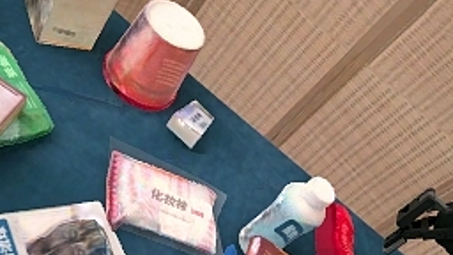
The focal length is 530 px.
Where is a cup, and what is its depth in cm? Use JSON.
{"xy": [138, 68], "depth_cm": 73.1}
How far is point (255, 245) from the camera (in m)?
0.69
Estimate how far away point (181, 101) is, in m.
0.84
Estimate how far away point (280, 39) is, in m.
1.67
